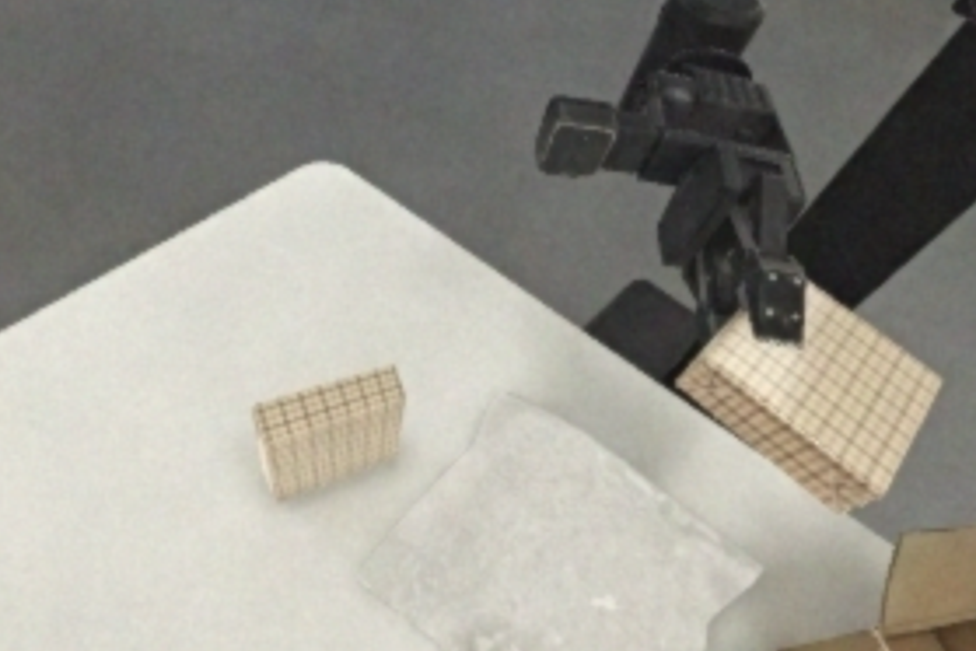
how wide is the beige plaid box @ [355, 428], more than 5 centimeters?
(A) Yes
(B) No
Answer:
A
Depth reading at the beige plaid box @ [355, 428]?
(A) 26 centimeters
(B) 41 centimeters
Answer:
B
